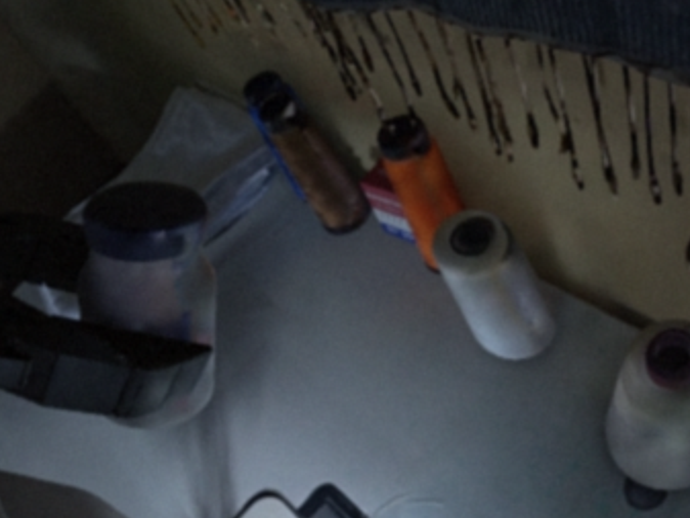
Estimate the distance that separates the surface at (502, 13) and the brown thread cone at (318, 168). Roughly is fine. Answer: Roughly 27 cm in a straight line.
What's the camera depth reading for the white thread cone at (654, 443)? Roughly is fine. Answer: Somewhere near 27 cm.
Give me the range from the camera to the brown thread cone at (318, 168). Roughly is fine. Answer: Looks like 47 cm.
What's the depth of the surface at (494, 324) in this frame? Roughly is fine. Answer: The surface at (494, 324) sits about 35 cm away.
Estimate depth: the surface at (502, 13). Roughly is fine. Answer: 21 cm or so.
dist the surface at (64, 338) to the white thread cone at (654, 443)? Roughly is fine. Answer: I'd say 27 cm.
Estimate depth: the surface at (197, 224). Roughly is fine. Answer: It's 24 cm away.
